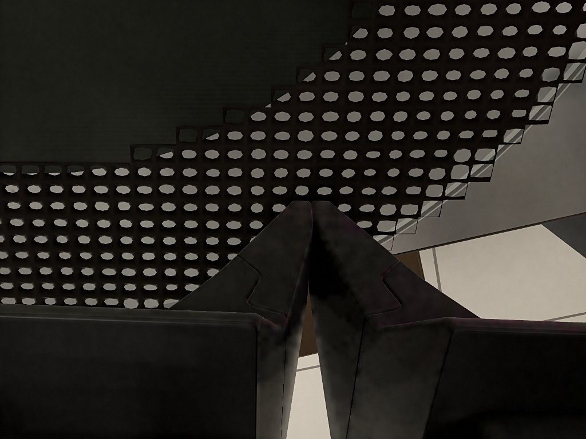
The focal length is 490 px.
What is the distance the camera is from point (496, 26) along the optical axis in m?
0.098

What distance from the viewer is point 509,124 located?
0.345 ft

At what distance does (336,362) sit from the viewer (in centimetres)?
7.9

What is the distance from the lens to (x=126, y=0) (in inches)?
3.80

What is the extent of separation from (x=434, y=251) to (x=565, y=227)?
0.467m

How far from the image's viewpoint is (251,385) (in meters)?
0.040

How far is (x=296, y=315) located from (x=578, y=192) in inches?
7.38

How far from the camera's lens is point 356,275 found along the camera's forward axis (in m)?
0.072

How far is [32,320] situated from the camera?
0.036 meters

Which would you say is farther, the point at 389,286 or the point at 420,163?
the point at 420,163

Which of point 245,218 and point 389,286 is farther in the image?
point 245,218

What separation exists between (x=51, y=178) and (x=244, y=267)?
6.2 centimetres

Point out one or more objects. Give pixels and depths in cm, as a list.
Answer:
- black mesh disc (103, 76): 10.2 cm

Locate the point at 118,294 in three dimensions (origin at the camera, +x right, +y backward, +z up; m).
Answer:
(-0.043, -0.120, -0.019)

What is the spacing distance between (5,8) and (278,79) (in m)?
0.056

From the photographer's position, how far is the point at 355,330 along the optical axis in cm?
6.7

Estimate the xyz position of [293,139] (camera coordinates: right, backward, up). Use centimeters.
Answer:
(0.0, -10.6, 1.8)
